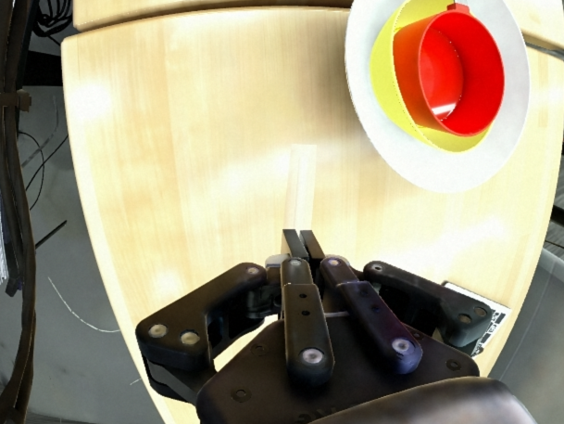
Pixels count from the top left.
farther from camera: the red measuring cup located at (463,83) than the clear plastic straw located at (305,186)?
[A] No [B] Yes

B

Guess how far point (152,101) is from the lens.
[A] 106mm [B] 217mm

B

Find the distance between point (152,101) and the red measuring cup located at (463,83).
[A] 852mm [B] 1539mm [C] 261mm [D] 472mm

C

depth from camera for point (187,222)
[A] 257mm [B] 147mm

A

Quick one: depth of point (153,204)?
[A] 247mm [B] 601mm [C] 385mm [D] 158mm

A

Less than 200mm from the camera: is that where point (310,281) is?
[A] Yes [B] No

A

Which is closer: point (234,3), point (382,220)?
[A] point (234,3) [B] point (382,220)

A

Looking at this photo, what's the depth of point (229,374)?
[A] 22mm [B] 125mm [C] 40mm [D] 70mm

D

